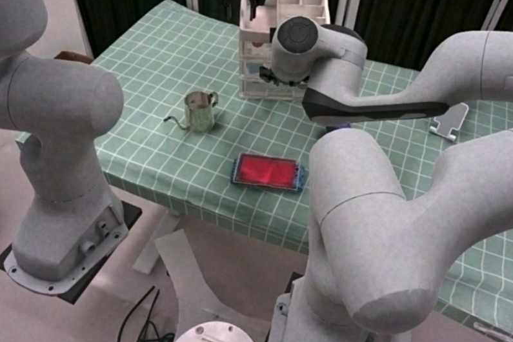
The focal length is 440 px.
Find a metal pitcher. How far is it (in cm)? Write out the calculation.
Pixel: (196, 119)
Edge pixels: (187, 129), (194, 91)
Size in pixels = sqrt((194 - 187)^2 + (129 - 91)^2) = 39 px
Actual size ≈ 9.3 cm
Depth = focal length * actual size / size in pixels = 440 * 9.3 / 39 = 104.9 cm
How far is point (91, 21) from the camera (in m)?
1.838
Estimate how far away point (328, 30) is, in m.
0.794
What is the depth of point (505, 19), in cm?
137.5
